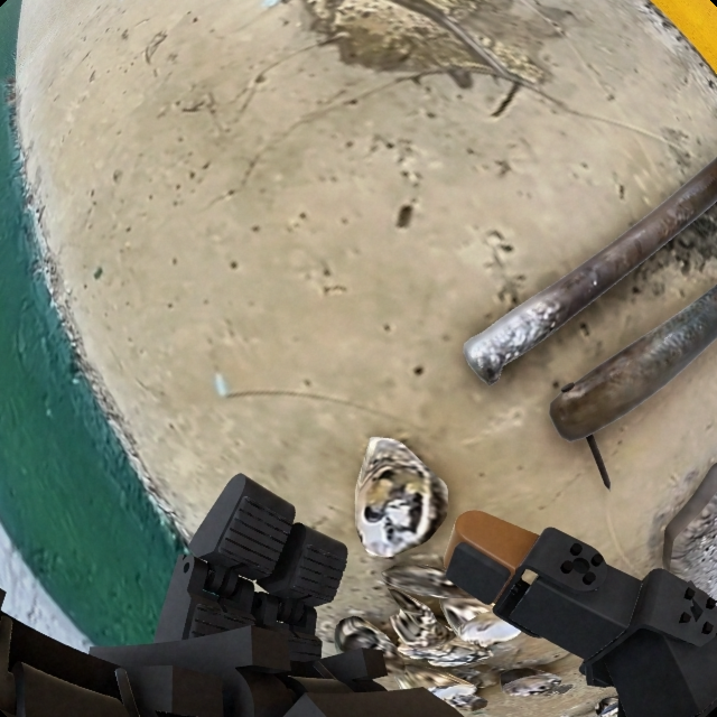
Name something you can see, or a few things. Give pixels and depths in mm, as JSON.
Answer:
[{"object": "oyster shell", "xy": [407, 495], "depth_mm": 162}, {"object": "brown metal rod", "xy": [610, 267], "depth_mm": 112}, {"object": "bar", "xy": [590, 391], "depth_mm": 119}]

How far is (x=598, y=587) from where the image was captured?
6.9cm

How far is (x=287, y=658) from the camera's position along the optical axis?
0.085 ft

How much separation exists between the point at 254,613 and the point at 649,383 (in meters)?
0.18

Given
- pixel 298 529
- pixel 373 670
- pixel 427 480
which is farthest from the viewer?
pixel 427 480

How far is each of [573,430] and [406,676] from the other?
9.14 inches

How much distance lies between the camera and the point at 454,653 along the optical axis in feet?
0.59

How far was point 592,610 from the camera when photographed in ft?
0.21

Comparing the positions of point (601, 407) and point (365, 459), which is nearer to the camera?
point (601, 407)

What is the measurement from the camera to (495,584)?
88 mm

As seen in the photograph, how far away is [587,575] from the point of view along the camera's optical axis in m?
0.07

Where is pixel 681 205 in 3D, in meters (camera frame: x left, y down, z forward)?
(-0.145, -0.068, 0.095)

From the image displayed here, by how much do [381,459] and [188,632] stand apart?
0.11 metres

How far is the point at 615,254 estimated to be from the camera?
0.363ft

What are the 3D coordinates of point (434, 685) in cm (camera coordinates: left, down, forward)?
(-5.6, 24.0, 16.9)

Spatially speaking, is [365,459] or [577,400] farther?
[365,459]

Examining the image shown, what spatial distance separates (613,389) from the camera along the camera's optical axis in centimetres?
11.4
